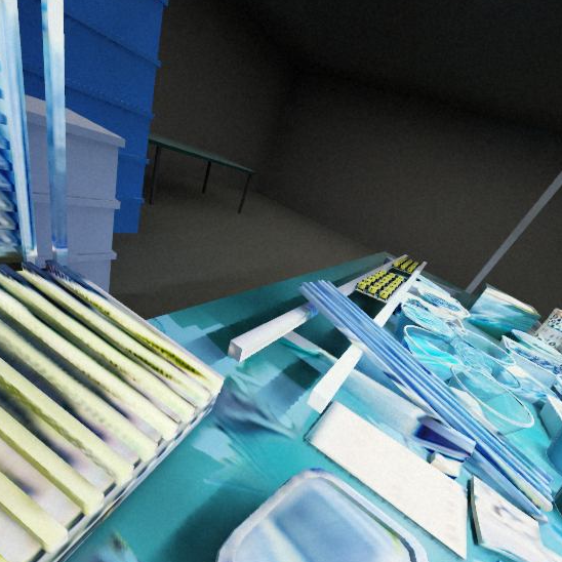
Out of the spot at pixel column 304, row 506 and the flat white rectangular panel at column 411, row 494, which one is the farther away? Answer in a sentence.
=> It would be the flat white rectangular panel at column 411, row 494.
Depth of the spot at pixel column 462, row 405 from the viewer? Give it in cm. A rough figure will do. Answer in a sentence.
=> Its depth is about 46 centimetres.
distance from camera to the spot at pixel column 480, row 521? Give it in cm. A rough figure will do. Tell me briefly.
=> About 30 centimetres.
